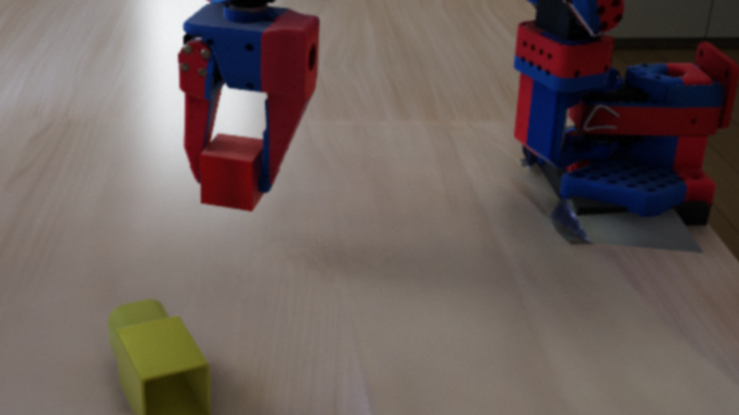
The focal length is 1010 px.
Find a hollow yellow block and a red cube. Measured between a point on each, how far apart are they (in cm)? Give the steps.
Hollow yellow block: pixel (146, 374), depth ≈ 43.1 cm
Red cube: pixel (238, 190), depth ≈ 55.6 cm
Offset across the image ≈ 8.5 cm
Depth offset = 55.6 − 43.1 = 12.5 cm
Distance = √(offset across the image² + depth offset²) = √(8.5² + 12.5²) = 15.1 cm
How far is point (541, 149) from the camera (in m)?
0.615
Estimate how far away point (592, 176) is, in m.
0.619
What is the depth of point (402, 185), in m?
0.662
